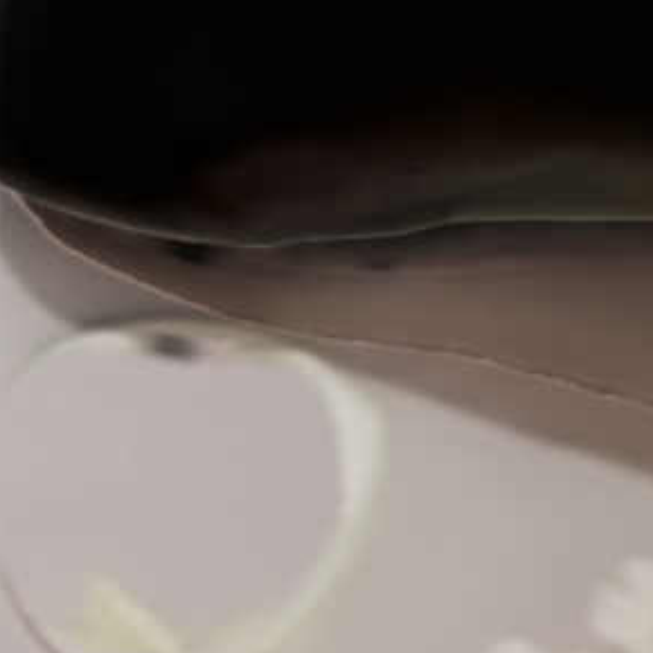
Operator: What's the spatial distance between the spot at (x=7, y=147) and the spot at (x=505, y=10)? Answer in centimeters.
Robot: About 8 cm.
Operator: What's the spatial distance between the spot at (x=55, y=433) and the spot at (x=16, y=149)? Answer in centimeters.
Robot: About 4 cm.
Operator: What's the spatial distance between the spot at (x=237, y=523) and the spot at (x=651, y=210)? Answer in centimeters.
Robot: About 7 cm.
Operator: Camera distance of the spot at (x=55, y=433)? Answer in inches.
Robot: About 9 in.
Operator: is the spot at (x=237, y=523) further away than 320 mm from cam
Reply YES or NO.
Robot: NO.
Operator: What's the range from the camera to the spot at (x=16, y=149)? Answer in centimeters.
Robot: About 21 cm.
